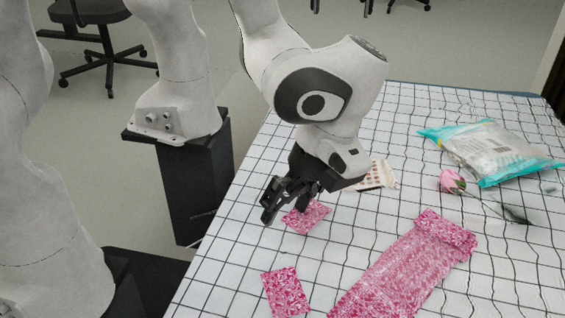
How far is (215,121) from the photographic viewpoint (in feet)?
3.32

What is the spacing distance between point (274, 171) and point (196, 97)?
236mm

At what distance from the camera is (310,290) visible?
67.8cm

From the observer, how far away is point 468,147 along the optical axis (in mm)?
927

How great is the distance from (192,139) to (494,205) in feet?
2.12

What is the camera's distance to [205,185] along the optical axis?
3.470 feet

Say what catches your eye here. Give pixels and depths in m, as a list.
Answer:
- table (528, 93): 1.191 m
- pink strip (396, 297): 0.662 m
- pink patterned rectangle (315, 210): 0.820 m
- pink rose flower (454, 188): 0.841 m

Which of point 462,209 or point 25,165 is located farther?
point 462,209

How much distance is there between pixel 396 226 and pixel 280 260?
224 millimetres

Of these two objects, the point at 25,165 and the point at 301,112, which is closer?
the point at 25,165

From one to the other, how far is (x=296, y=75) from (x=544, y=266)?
0.53 metres

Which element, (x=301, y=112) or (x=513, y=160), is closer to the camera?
(x=301, y=112)

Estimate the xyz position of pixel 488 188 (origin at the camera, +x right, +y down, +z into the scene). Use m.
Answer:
(0.414, 0.060, 0.871)

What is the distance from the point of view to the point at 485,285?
0.69 metres

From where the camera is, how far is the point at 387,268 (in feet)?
2.32

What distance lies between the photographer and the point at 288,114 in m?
0.57

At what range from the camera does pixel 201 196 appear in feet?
3.56

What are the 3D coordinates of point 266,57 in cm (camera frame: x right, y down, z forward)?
(-2.2, -13.9, 59.0)
